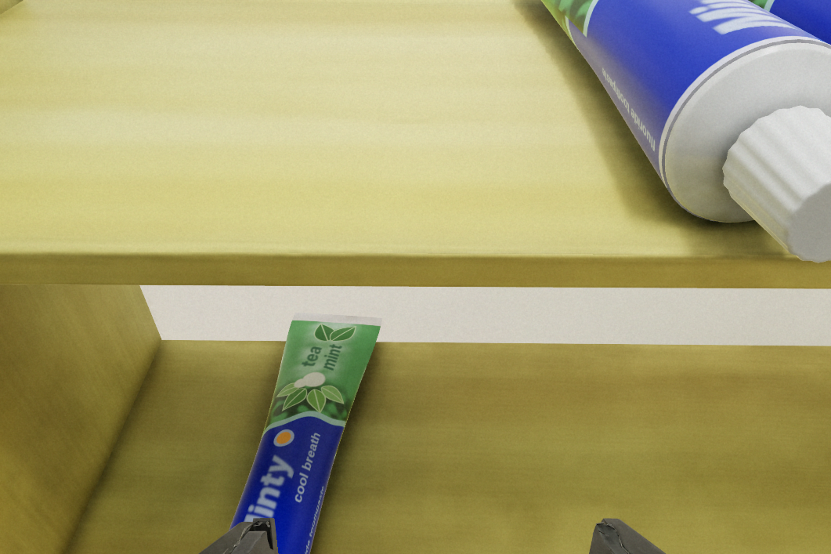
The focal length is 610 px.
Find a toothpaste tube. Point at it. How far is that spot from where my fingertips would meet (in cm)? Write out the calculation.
Where the fingertips would meet: at (429, 553), depth ≈ 9.3 cm
Toothpaste tube: at (341, 345), depth ≈ 30.9 cm
Ahead = object depth - fingertip depth = 30.9 - 9.3 = 21.6 cm
Right of the fingertips ≈ -4.0 cm
Down from the fingertips ≈ -2.1 cm
Distance = √(ahead² + right² + down²) = √(21.6² + (-4.0)² + (-2.1)²) = 22.1 cm
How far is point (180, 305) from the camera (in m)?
0.477
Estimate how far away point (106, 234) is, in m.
0.112
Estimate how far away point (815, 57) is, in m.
0.093
